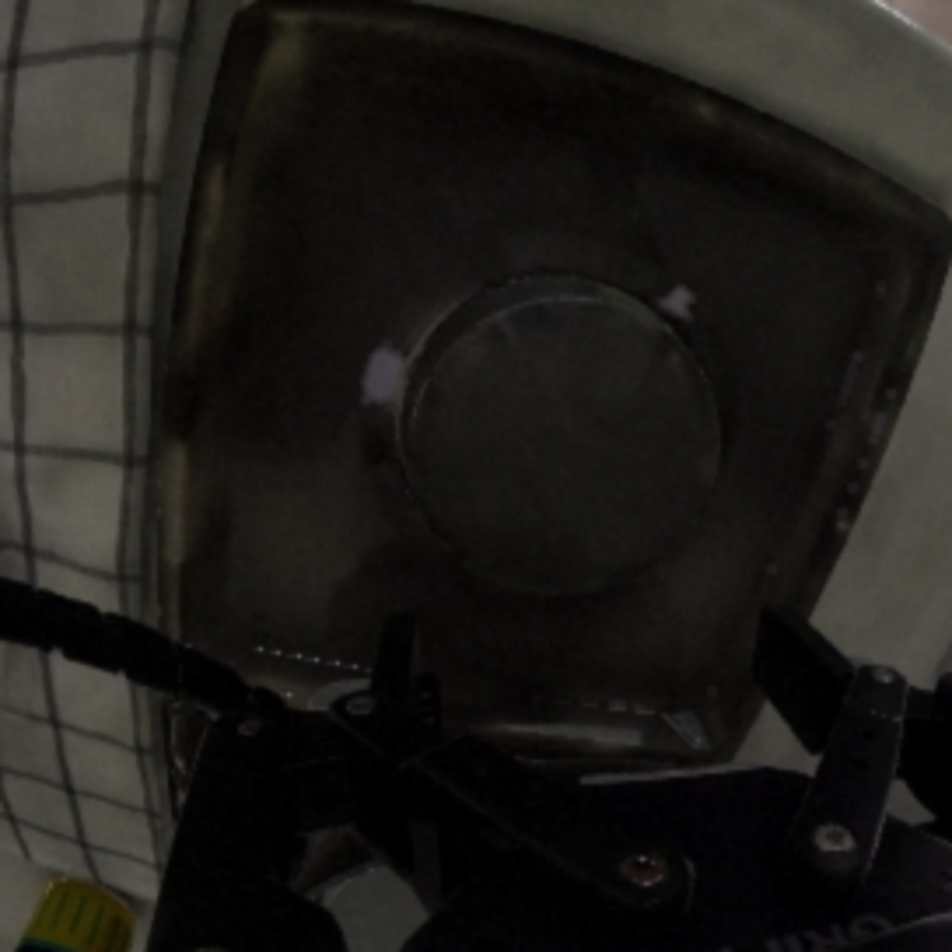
> How wide is the stove burner at (544, 449) from the gripper's point of view? Roughly is fine. Don't use digits.
Three inches.
